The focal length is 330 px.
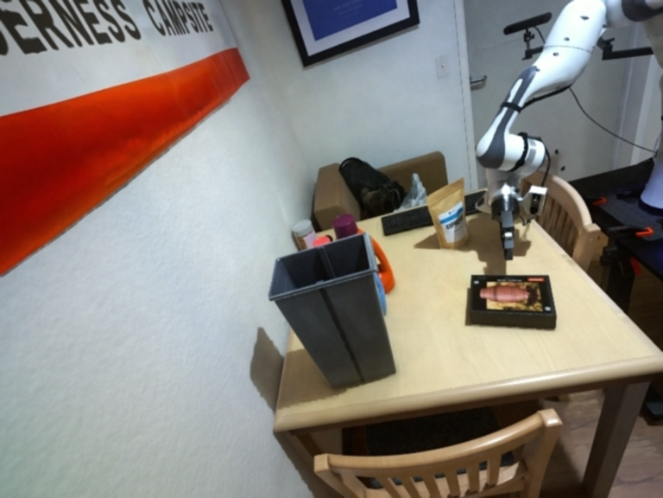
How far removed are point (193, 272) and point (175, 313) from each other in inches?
4.36

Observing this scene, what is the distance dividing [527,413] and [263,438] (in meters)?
1.169

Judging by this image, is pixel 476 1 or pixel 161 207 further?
pixel 476 1

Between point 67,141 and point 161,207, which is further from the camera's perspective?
point 161,207

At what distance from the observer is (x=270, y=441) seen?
0.849 m

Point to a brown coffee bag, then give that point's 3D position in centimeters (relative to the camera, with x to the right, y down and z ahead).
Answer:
[453, 206], at (41.5, -14.5, 113.8)

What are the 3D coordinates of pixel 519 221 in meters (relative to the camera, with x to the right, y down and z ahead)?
(0.669, -0.097, 1.194)

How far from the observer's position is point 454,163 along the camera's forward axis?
216.8cm

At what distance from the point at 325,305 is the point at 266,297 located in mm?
378

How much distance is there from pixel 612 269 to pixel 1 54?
1714mm

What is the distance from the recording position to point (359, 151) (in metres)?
2.141

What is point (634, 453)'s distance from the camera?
47.17 inches

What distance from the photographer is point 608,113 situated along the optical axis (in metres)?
2.120

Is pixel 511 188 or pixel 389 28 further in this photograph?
pixel 389 28

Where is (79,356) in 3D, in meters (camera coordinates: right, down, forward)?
(-0.324, 0.138, 0.432)

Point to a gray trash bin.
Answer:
[327, 329]

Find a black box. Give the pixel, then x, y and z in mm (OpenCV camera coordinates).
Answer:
(492, 309), at (419, 156, 871)

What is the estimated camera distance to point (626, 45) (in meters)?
1.902

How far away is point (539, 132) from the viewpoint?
2283 millimetres

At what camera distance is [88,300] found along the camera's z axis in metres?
0.463

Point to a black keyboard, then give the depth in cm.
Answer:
(413,220), 137.8 cm
